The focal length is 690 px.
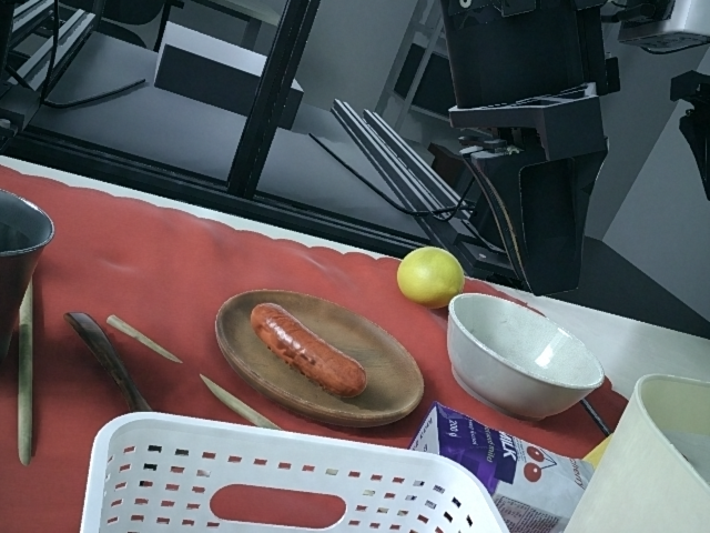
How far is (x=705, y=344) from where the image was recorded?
909 millimetres

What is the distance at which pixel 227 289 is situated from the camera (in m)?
0.523

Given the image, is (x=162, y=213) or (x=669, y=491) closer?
(x=669, y=491)

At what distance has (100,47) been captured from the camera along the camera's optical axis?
1.193m

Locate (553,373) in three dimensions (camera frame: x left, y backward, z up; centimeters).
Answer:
(-16.4, -57.0, -8.9)

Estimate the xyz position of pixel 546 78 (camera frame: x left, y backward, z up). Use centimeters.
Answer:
(-8.0, -28.7, 7.9)

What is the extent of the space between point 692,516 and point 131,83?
0.973m

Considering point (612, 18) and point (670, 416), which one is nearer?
point (670, 416)

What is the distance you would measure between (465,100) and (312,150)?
0.807 meters

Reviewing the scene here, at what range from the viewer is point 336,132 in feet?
4.259

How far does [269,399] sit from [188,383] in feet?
0.177

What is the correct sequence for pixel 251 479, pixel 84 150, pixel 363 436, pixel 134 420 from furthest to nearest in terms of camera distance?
pixel 84 150, pixel 363 436, pixel 251 479, pixel 134 420

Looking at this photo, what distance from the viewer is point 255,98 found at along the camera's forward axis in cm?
76.0

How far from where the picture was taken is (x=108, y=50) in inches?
46.93

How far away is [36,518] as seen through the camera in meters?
0.266

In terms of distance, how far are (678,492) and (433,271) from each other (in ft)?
1.288

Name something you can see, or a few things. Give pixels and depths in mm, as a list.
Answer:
- yellow lemon [424, 284]: 614 mm
- sausage [290, 338]: 439 mm
- wooden chopstick [250, 414]: 389 mm
- black wire [371, 185]: 1015 mm
- white plastic basket [181, 433]: 239 mm
- dark brown wooden spoon [80, 321]: 402 mm

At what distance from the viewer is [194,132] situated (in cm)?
93.4
